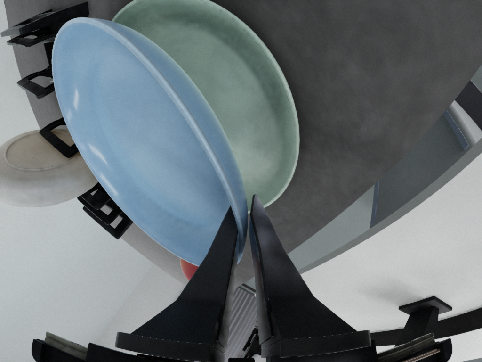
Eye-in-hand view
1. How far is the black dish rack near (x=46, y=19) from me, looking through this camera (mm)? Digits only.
116
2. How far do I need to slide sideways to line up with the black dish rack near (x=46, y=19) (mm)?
left 181
